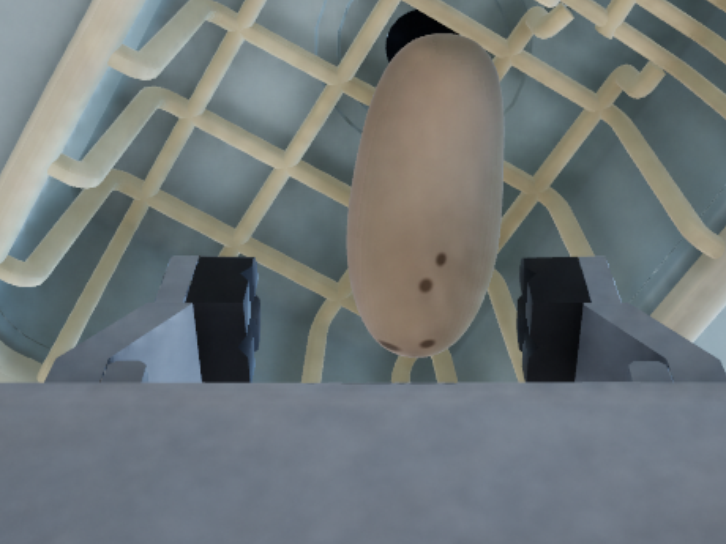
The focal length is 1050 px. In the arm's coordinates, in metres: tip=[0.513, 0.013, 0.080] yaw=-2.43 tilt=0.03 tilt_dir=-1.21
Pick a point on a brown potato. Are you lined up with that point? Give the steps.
Brown potato: pixel (406, 202)
Going straight down, the gripper lands at: (387, 199)
Gap right in the picture ≈ 0.004 m
Gap up in the picture ≈ 0.000 m
Picture right, in the arm's axes = (cos(yaw), sin(yaw)) = (cos(-2.43), sin(-2.43)) = (-0.757, -0.653)
Picture up, in the arm's axes = (-sin(yaw), cos(yaw)) = (0.653, -0.757)
Move = gap right × picture right + gap up × picture up = 0.004 × (-0.757, -0.653) + 0.000 × (0.653, -0.757) = (-0.003, -0.003) m
Goal = tip + move = (0.513, 0.013) + (-0.003, -0.003) = (0.510, 0.010) m
Distance to move = √((-0.003)² + (-0.003)²) = 0.004 m
Lined up (within 0.02 m)? 0.004 < 0.02, so yes
